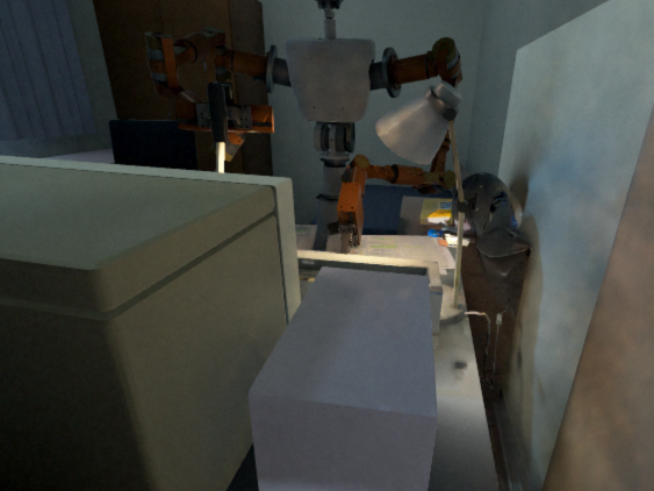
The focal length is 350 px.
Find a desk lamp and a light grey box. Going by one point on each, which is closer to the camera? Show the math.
Desk lamp: pixel (437, 113), depth ≈ 58.0 cm
Light grey box: pixel (349, 356), depth ≈ 30.7 cm
Depths: 30.7 < 58.0
Answer: light grey box
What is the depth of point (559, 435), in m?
0.790
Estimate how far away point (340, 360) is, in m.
0.302
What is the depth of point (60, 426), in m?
0.242
